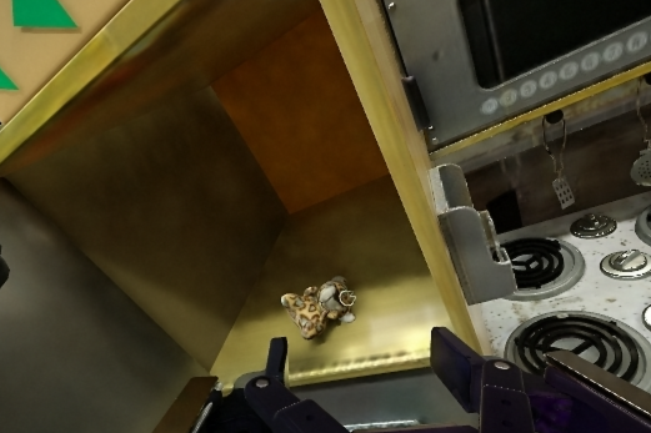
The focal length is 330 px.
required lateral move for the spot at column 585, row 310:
right
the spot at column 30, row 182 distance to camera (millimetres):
259
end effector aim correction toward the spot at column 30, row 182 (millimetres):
left: 237 and up: 82
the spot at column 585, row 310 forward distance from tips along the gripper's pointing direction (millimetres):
210
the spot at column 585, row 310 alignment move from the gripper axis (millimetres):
right: 322 and down: 66
